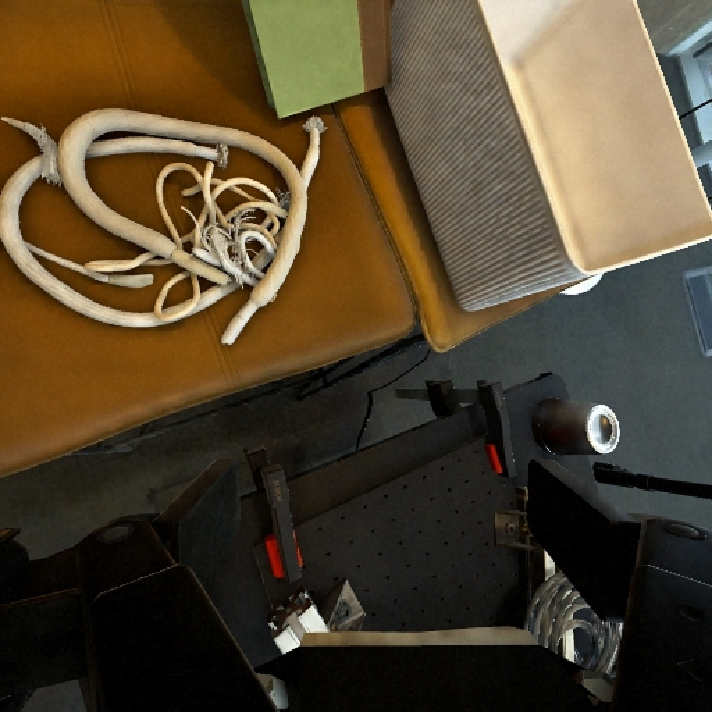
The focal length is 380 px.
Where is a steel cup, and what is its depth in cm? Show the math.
Position in the image: (568, 417)
Opposite edges: (575, 400), (575, 454)
Apparent size = 454 - 400 = 54 px
Real size: about 6.5 cm
Distance = focal length * real size / apparent size = 380 * 6.5 / 54 = 45.7 cm
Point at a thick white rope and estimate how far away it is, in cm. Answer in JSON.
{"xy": [167, 249], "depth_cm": 36.7}
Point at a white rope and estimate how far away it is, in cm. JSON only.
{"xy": [38, 276], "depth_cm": 32.0}
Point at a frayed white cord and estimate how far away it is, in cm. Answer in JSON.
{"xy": [220, 256], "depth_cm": 36.6}
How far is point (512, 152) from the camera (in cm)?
34.2
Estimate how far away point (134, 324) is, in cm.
35.6
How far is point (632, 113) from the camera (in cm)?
48.8
